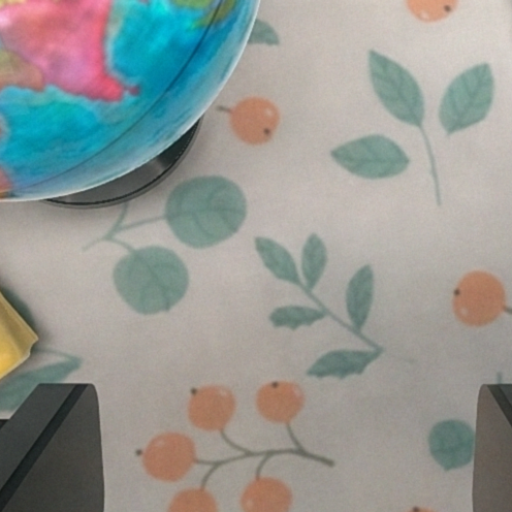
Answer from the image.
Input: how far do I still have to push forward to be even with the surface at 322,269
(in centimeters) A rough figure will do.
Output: 26 cm
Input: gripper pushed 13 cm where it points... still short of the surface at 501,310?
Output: yes
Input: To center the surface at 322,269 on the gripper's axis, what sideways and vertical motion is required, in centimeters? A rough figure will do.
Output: right 1 cm and down 4 cm
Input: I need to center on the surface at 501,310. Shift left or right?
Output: right
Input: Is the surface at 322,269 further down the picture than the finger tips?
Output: no
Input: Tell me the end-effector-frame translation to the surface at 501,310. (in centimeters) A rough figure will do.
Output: right 9 cm, down 6 cm and forward 26 cm
